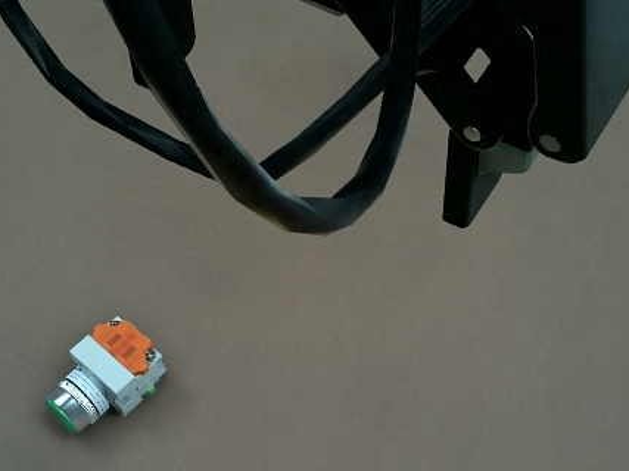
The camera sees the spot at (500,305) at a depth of 86.6 cm.
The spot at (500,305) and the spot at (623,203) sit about 10.4 cm from each other.
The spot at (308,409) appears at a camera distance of 83.3 cm.
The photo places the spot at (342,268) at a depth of 88.2 cm.
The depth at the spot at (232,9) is 99.3 cm.
